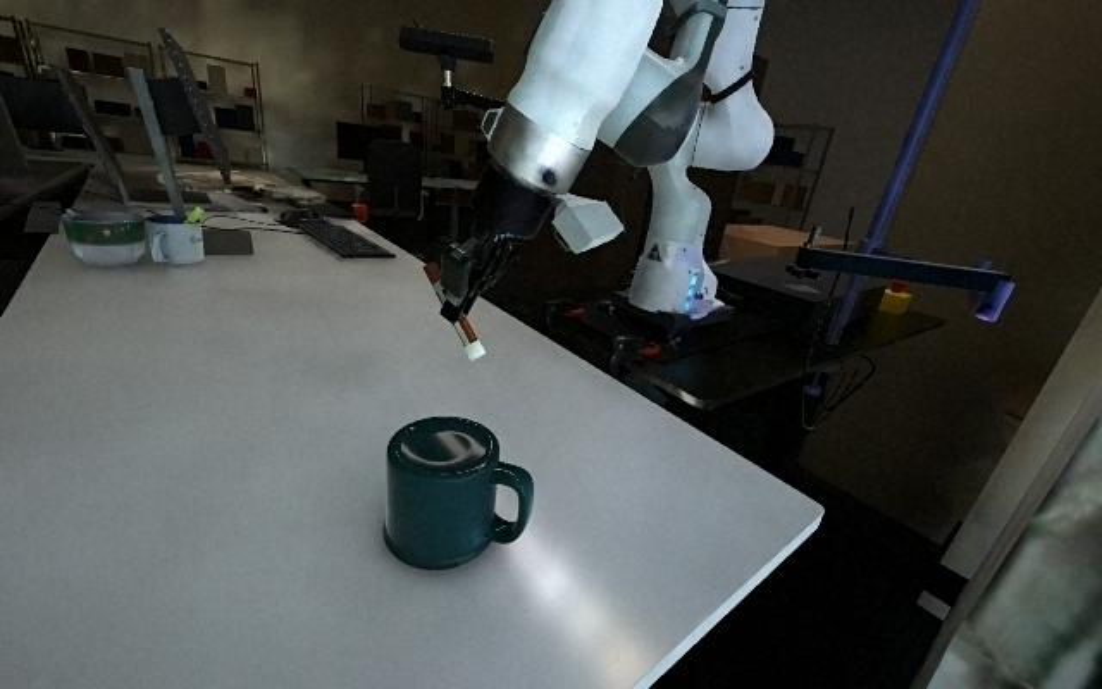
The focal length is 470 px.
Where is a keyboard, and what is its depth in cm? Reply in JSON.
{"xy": [343, 243], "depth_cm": 138.6}
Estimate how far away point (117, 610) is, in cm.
33.8
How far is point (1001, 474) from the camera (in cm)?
129.5
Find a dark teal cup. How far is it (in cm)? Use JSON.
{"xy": [424, 460], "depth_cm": 39.1}
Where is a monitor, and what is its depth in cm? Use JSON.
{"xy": [159, 99], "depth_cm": 108.5}
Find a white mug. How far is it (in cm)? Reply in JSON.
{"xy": [181, 242], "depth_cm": 105.4}
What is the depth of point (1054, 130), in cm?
134.1
